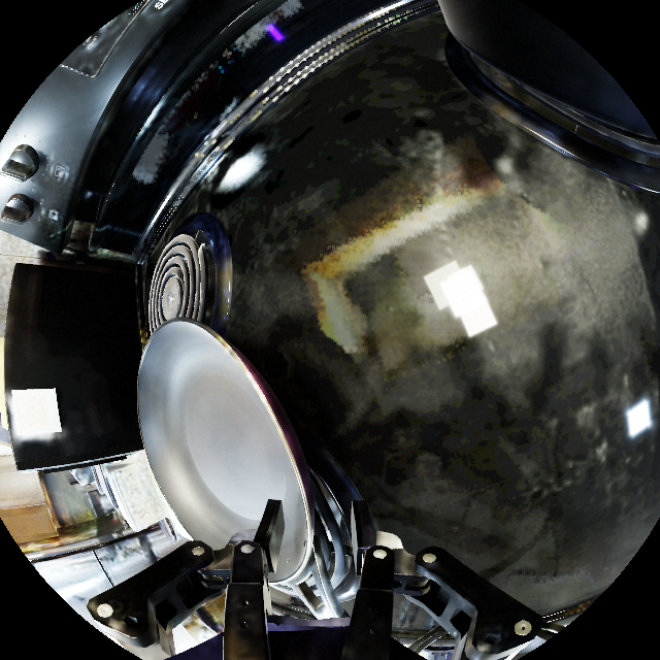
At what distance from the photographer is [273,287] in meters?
0.182

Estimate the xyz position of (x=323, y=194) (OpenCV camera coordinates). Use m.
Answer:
(-0.005, -0.092, 0.162)

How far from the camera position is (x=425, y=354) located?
12.8cm

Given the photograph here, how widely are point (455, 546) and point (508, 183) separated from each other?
0.212m

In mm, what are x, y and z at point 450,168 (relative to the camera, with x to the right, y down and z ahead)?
(68, -92, 118)

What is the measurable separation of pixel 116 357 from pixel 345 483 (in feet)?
1.247

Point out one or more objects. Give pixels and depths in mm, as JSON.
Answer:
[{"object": "stove burner coil", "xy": [193, 290], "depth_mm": 219}]

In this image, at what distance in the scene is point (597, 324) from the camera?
7.9 cm

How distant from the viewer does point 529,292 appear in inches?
3.94

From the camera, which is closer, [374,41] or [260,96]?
[374,41]

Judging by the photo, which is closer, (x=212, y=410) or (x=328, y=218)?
(x=328, y=218)

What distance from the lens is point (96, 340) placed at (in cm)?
28.5

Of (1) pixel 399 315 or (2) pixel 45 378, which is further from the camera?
(2) pixel 45 378

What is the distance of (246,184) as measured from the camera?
8.09 inches

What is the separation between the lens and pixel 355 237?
0.149 meters

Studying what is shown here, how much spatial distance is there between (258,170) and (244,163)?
0.030 meters

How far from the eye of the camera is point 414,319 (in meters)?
0.131

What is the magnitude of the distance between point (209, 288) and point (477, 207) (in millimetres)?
283
